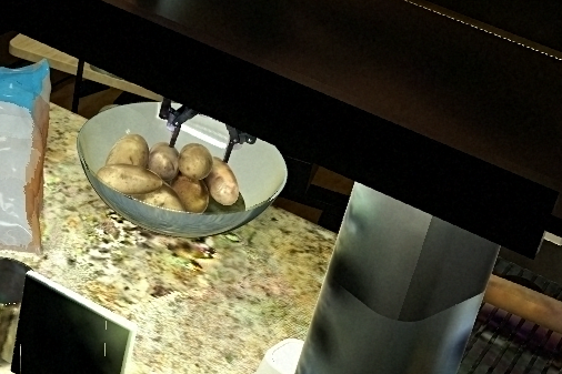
Check whether the width of the brown potato @ (202, 164) is under 0.07 feet. (Y/N)
=> N
